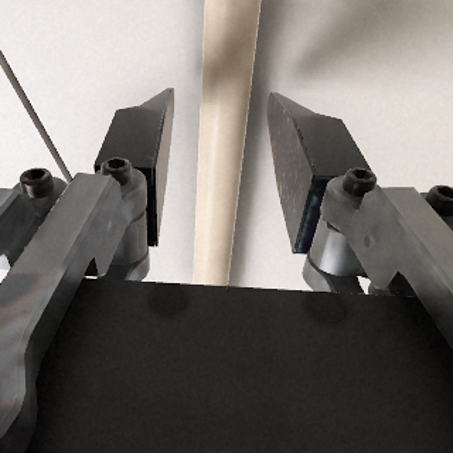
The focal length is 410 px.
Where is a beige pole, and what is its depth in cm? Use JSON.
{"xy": [224, 84], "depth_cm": 12.3}
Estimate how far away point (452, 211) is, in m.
0.07
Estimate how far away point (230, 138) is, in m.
0.13
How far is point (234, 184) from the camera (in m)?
0.15
